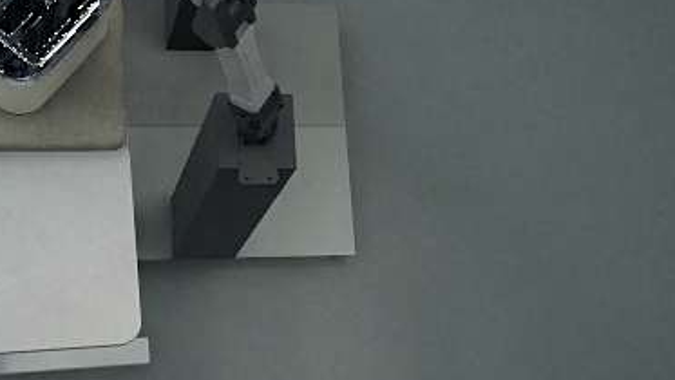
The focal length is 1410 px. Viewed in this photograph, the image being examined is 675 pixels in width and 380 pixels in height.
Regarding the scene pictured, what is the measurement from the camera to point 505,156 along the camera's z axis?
3475 mm

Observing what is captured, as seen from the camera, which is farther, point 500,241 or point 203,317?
point 500,241

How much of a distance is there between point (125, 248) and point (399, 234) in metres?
1.054

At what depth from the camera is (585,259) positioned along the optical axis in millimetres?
3448

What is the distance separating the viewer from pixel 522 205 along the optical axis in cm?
345.0

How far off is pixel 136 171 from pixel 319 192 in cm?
42.4

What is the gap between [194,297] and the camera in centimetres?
320.6

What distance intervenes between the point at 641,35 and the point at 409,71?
647mm

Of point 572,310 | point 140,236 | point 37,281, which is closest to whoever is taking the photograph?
point 37,281

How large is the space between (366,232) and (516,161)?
43.4 cm

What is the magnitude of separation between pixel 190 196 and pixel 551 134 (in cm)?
108.5

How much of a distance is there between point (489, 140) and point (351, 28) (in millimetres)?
440

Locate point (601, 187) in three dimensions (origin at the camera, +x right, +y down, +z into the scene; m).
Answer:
(0.660, -0.007, 3.511)

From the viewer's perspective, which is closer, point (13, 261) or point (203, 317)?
point (13, 261)

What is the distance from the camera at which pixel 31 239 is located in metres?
2.406

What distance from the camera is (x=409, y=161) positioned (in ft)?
11.202

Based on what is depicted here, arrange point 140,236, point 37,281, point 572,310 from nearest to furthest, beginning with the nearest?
point 37,281 < point 140,236 < point 572,310

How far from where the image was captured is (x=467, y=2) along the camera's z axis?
140.47 inches

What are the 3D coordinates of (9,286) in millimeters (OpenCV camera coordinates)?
(-553, 163, 2376)

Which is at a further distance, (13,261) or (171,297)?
(171,297)

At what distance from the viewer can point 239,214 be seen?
9.170ft

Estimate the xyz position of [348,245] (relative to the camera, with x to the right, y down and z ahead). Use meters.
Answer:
(0.025, 0.127, 3.250)

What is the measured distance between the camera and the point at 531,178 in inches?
136.81
